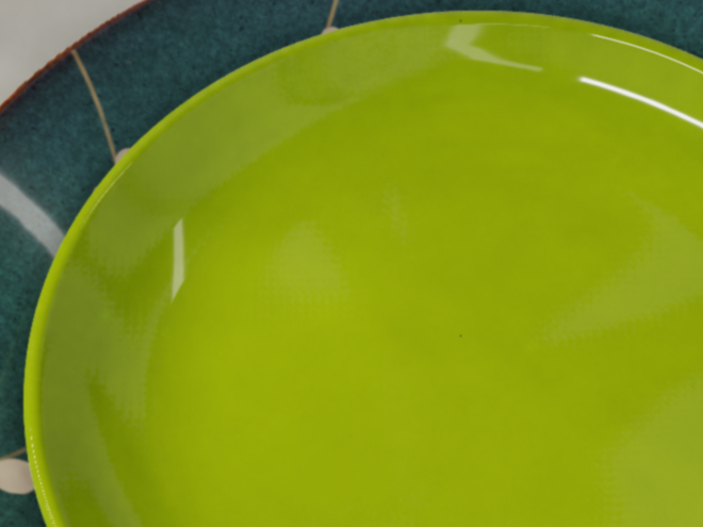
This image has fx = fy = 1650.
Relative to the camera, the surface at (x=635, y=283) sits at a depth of thirty centimetres.
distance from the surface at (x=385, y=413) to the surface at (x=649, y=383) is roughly five centimetres
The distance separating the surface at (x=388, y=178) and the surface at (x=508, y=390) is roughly five centimetres.
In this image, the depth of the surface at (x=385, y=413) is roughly twenty-eight centimetres.
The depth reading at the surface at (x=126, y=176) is thirty centimetres.
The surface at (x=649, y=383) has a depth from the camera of twenty-eight centimetres.
